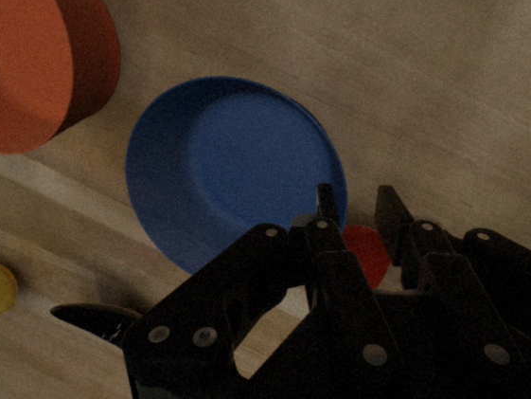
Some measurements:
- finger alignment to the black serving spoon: Left by 19.1 centimetres, then down by 14.0 centimetres.
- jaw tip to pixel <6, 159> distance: 26.7 centimetres.
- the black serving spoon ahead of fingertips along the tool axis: 6.8 centimetres.
